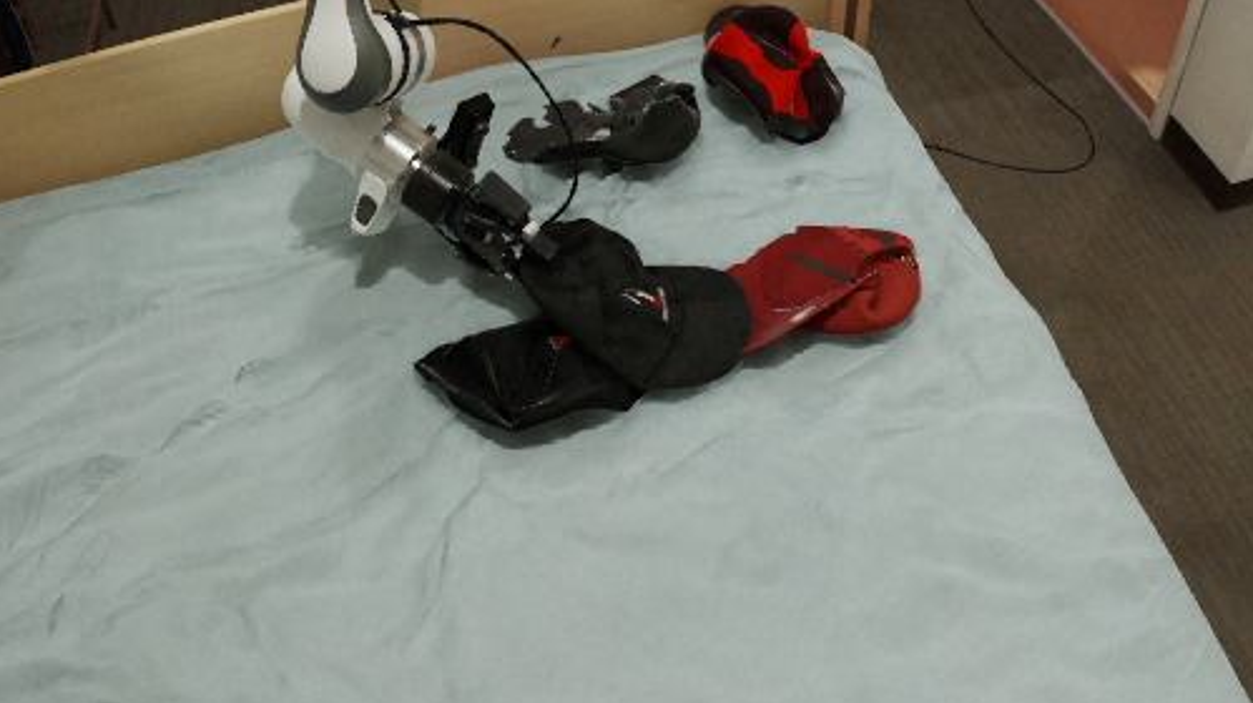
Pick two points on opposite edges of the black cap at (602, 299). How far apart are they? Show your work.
True size ≈ 25.6 cm
Endpoints: (517, 266), (743, 355)
Size in pixels = sqrt((743 - 517)^2 + (355 - 266)^2) = 243 px
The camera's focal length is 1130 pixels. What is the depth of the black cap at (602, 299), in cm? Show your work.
Distance from the camera = focal length * true size / size in pixels = 1130 * 25.6 / 243 = 119.0 cm
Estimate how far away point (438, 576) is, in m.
1.042
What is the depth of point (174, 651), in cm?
96.9
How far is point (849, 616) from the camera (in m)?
1.002
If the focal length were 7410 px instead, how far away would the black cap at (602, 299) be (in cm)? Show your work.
Distance from the camera = focal length * true size / size in pixels = 7410 * 25.6 / 243 = 780.6 cm
